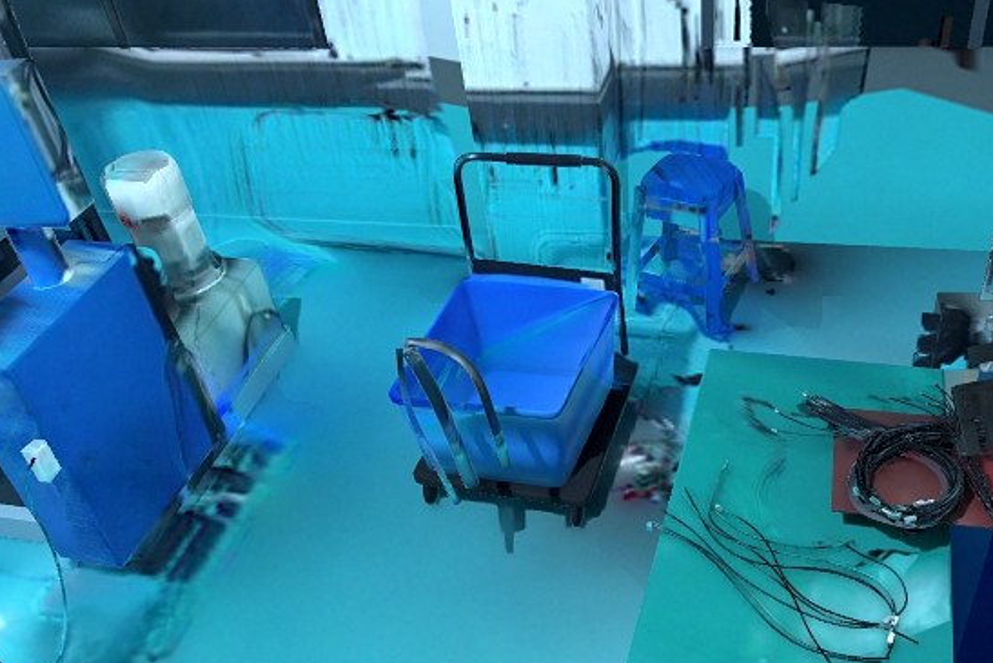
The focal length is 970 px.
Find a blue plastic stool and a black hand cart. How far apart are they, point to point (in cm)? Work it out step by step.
Blue plastic stool: pixel (705, 197), depth ~ 308.2 cm
Black hand cart: pixel (563, 160), depth ~ 268.0 cm
Offset in the image plane ~ 44.9 cm
Depth offset = 308.2 - 268.0 = 40.2 cm
Distance = sqrt(offset in the image plane**2 + depth offset**2) = sqrt(44.9**2 + 40.2**2) = 60.3 cm
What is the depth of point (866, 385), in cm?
194.5
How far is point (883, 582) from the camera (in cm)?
158.8
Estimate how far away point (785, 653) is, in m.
1.503
